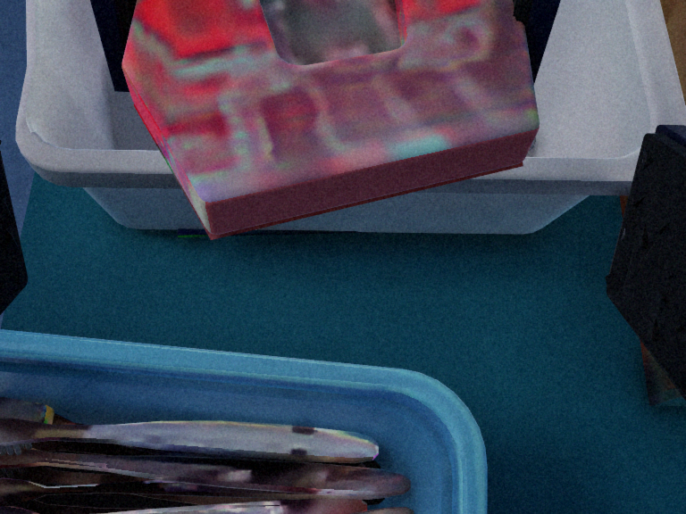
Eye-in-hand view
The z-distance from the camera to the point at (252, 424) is 26.6 centimeters.
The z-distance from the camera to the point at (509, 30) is 11.4 centimeters.
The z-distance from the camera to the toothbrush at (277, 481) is 25.6 centimeters.
